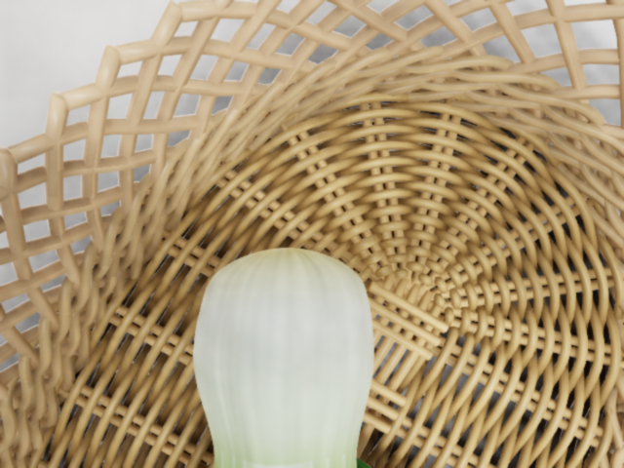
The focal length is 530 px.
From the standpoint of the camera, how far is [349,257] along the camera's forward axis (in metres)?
0.171

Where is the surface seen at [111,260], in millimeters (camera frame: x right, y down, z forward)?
(-60, 8, 158)

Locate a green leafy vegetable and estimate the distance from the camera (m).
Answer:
(273, 370), 0.121 m

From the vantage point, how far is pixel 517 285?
171 mm

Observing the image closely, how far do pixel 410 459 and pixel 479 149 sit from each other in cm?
10.7

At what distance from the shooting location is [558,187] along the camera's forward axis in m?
0.181

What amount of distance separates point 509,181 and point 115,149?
130 millimetres

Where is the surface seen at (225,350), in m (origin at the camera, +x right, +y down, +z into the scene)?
(-0.021, 0.028, 0.127)

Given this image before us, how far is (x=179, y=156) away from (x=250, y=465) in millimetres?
86

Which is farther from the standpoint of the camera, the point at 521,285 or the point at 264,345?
the point at 521,285

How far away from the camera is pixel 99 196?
0.144 metres

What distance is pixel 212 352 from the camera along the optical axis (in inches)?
5.15

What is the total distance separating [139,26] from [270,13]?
6.9 centimetres

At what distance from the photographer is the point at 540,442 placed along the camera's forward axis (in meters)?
0.173

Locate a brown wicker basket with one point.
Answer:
[314,185]

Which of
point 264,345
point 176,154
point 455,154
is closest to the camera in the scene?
point 264,345

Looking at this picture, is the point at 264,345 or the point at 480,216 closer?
the point at 264,345

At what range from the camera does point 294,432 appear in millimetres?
123

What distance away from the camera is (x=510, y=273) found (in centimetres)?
17.3
